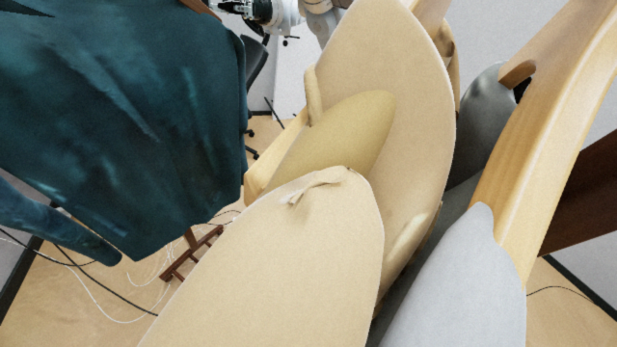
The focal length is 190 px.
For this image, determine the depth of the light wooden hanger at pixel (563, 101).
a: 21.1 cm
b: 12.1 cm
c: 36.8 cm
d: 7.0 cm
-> d
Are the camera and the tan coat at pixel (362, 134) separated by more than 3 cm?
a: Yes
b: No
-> a
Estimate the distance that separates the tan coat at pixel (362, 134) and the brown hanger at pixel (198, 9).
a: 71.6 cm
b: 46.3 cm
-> b
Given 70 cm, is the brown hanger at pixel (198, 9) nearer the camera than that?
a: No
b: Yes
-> b
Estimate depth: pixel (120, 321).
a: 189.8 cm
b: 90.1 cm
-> b
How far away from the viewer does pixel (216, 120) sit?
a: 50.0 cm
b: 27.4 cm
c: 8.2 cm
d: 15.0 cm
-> a
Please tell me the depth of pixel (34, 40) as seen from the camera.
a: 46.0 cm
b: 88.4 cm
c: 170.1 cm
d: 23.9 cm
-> d
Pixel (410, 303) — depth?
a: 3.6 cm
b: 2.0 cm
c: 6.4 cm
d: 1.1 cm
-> c
